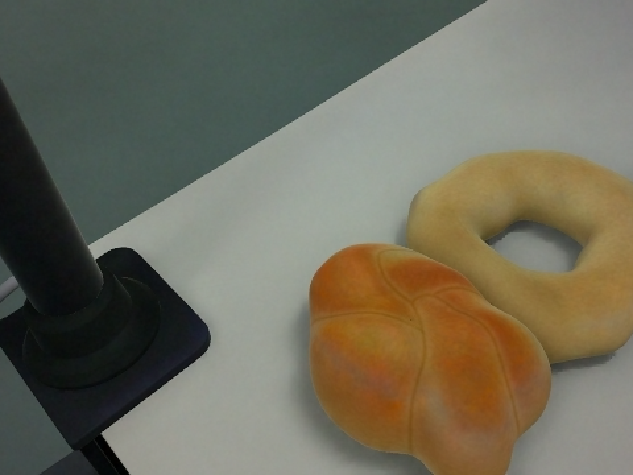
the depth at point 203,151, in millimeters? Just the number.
1551
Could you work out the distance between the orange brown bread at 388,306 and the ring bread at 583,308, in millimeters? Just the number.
74
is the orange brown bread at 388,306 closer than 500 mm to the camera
Yes.
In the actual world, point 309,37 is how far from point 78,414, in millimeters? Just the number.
1633
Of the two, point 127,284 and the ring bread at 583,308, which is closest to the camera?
ring bread at 583,308
